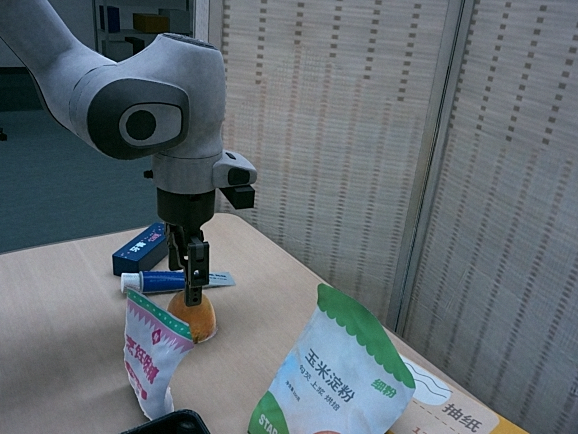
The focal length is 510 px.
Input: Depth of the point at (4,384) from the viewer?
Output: Approx. 64.0 cm.
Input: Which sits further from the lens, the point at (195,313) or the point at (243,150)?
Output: The point at (243,150).
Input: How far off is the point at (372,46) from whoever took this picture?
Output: Approx. 98.6 cm.
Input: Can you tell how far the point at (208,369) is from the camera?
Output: Approx. 69.4 cm.
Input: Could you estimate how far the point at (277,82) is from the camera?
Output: Approx. 104.5 cm.
